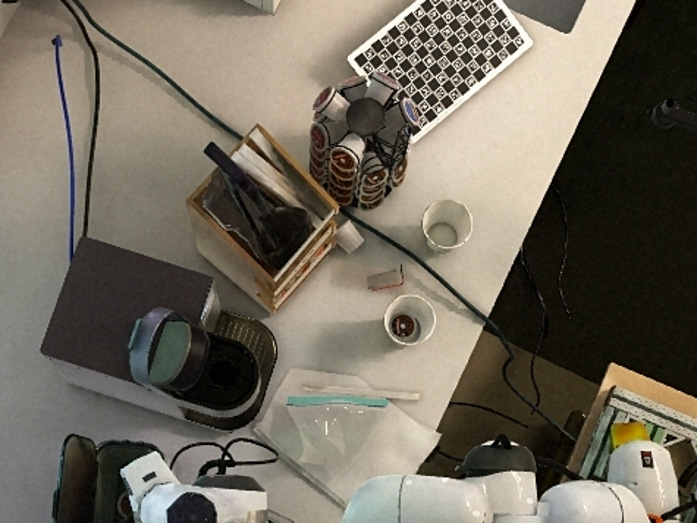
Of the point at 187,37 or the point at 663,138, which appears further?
the point at 663,138

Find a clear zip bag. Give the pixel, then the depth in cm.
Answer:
(325, 442), 290.5 cm

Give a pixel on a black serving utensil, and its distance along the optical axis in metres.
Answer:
(289, 229), 2.686 metres

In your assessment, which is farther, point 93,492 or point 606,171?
point 606,171

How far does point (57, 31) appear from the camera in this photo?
3.087 metres

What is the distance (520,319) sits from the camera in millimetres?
3895

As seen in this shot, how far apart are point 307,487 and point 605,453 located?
1.806 ft

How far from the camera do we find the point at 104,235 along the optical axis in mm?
3013

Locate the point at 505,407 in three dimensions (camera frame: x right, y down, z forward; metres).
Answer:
(0.361, 0.336, 3.855)

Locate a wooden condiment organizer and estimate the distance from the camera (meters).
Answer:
(229, 243), 2.647 meters

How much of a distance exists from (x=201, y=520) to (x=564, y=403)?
5.390 ft

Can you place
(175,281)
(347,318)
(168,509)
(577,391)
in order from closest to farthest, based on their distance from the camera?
(168,509) < (175,281) < (347,318) < (577,391)

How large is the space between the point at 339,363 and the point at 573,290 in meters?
1.081

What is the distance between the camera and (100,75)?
3.073 metres

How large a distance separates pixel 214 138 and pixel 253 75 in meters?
0.139

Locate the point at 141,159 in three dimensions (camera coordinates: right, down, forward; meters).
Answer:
(-0.376, -0.185, 3.044)

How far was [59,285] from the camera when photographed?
9.815 ft

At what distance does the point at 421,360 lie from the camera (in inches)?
117.73

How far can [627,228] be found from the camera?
3.948 meters

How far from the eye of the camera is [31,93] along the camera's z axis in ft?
10.043
